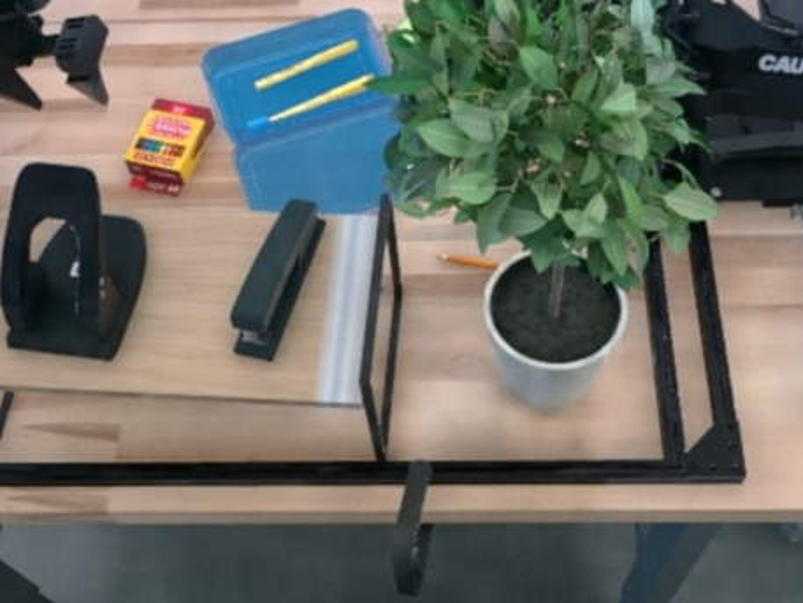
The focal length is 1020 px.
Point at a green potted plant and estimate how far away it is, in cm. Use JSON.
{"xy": [578, 292], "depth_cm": 96.6}
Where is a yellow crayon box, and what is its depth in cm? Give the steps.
Position in the image: (178, 125)
Edges: (145, 189), (188, 104)
Size in pixels = √((188 - 145)² + (189 - 104)²) = 95 px
Real size ≈ 11.6 cm
Distance = focal length · real size / size in pixels = 1020 · 11.6 / 95 = 124.5 cm
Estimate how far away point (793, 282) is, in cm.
109.7
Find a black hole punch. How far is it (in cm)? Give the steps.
Position in the image: (88, 306)
Edges: (62, 354), (85, 167)
Size in pixels = √((85 - 62)² + (354 - 167)²) = 188 px
Real size ≈ 17.0 cm
Distance = focal length · real size / size in pixels = 1020 · 17.0 / 188 = 92.2 cm
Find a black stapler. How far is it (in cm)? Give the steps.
Position in the image: (271, 299)
Edges: (243, 356), (305, 200)
Size in pixels = √((305 - 243)² + (356 - 200)²) = 168 px
Real size ≈ 15.7 cm
Distance = focal length · real size / size in pixels = 1020 · 15.7 / 168 = 95.3 cm
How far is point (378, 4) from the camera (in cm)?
132.3
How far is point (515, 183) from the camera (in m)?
0.668
